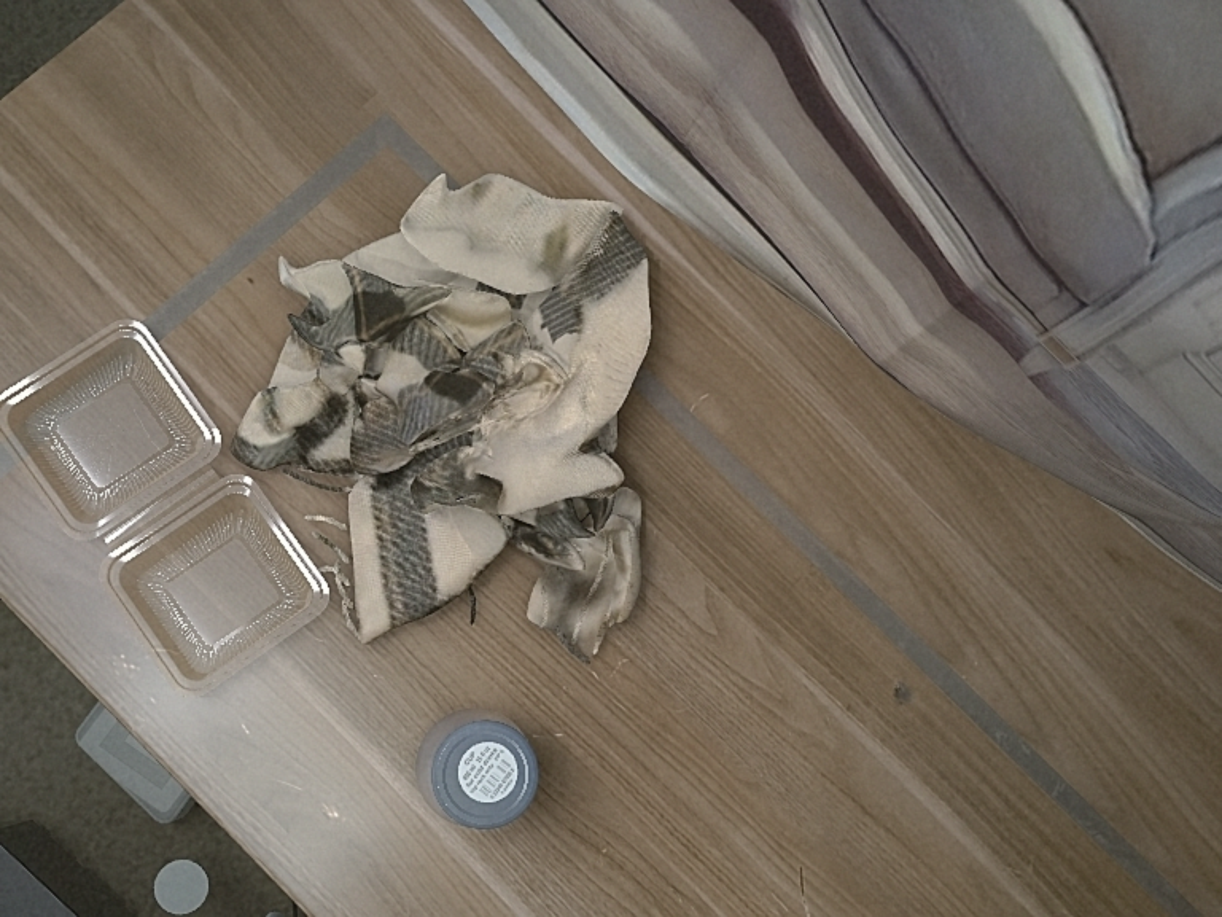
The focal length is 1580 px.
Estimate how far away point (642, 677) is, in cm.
123.0
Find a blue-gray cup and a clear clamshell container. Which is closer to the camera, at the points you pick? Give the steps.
Blue-gray cup: pixel (482, 744), depth ≈ 104.7 cm
Clear clamshell container: pixel (225, 542), depth ≈ 120.2 cm
Depths: 104.7 < 120.2
Answer: blue-gray cup
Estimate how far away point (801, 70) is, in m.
1.080
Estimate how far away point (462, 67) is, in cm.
129.0
